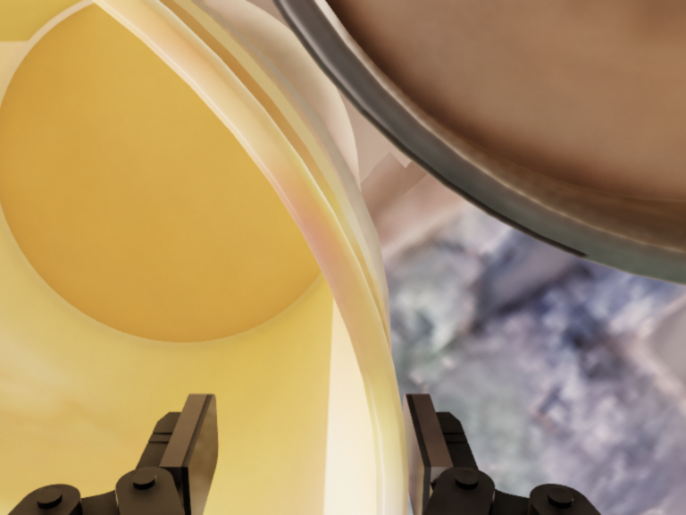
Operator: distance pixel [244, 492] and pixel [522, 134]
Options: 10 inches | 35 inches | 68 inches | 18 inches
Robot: 10 inches
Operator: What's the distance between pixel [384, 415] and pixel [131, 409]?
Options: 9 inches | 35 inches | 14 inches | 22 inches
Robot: 14 inches
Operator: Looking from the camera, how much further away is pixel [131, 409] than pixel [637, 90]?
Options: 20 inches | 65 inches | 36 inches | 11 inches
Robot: 11 inches
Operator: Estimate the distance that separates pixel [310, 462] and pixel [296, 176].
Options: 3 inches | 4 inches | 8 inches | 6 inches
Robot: 8 inches
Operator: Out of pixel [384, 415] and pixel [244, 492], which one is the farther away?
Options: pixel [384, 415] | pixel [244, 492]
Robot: pixel [244, 492]
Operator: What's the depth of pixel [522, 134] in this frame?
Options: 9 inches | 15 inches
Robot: 9 inches
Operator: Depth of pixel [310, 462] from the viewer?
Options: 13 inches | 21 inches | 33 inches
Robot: 13 inches
